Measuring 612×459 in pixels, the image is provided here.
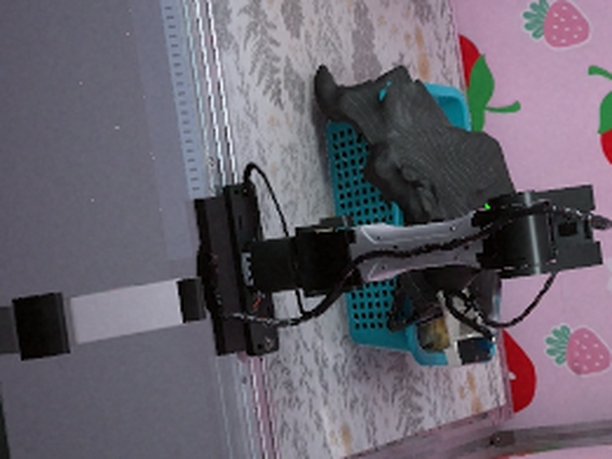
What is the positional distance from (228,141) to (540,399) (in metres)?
0.851

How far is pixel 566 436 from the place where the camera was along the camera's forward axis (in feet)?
15.533

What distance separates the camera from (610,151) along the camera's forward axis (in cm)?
470.5

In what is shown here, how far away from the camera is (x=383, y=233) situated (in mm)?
3954

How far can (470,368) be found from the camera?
15.251 feet

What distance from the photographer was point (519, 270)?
3.821 metres

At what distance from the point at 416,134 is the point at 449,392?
461 mm

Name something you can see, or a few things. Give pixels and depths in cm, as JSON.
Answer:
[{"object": "dark grey shirt", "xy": [406, 162], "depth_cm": 422.3}, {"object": "blue plastic basket", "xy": [376, 333], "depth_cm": 428.0}]

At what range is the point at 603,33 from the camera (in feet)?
15.414

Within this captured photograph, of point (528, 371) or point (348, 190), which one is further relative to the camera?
point (528, 371)

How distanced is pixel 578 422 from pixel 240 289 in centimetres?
86.1

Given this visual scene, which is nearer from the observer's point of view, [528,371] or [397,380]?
[397,380]

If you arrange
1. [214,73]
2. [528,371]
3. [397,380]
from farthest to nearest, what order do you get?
[528,371] → [397,380] → [214,73]

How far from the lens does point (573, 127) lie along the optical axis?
472.3cm

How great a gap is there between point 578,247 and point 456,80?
90.5cm

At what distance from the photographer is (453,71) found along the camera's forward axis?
15.497ft

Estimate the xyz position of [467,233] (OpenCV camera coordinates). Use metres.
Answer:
(0.178, 0.004, 3.867)

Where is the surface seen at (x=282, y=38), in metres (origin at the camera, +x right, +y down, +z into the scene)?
(-0.028, -0.232, 4.258)
